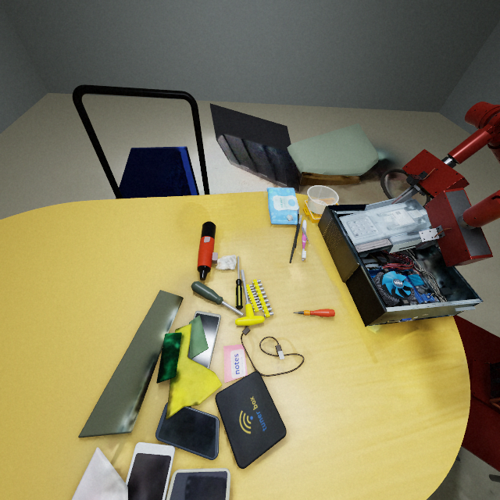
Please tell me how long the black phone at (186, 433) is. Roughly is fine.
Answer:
around 12cm
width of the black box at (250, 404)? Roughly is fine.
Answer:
Best guess: 11cm.
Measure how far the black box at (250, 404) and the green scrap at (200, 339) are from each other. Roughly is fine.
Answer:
Just about 17cm.
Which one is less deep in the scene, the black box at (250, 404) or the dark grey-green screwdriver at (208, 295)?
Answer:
Going with the black box.
